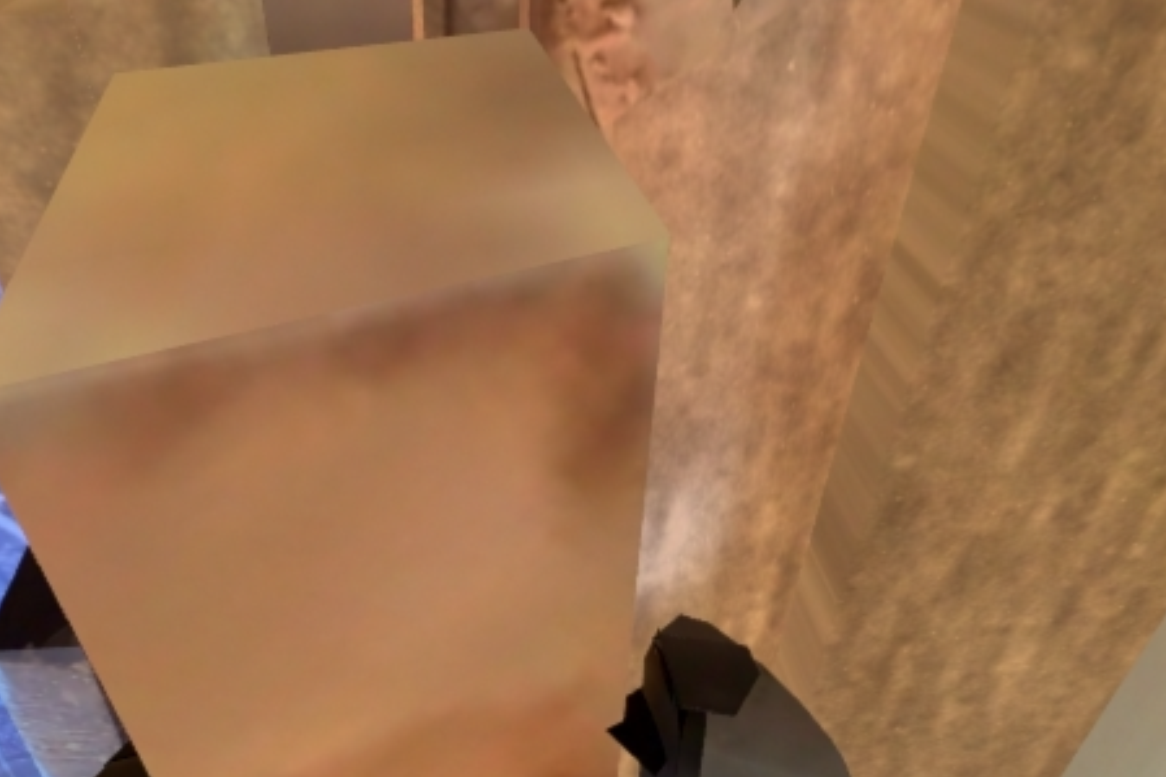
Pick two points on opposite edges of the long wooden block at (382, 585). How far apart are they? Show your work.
Real size ≈ 5.8 cm
Edge pixels: (34, 551), (633, 610)
Size in pixels = √((633 − 34)² + (610 − 551)²) = 602 px
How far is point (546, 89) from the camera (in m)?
0.100
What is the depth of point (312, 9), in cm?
11.8
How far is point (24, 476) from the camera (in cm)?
6.7
